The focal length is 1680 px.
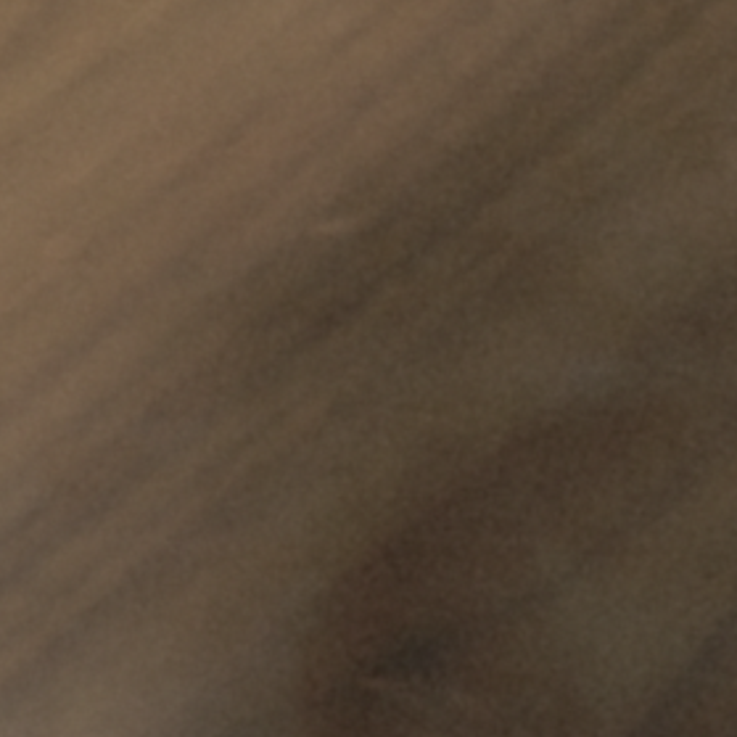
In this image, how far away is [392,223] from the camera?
195mm

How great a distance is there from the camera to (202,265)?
0.635 feet

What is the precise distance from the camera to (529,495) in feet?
0.61

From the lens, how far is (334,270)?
7.61 inches

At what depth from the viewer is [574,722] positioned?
0.18 meters

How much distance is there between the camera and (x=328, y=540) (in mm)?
186

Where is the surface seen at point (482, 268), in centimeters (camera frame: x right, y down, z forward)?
(1.3, -1.1, 19.3)

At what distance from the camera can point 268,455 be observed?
188 mm

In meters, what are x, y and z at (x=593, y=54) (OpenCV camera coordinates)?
(0.026, -0.037, 0.199)

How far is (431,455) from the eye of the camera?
0.19 m

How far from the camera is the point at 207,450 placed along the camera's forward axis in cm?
18.9

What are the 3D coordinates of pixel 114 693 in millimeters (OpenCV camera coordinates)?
(-28, 35, 183)
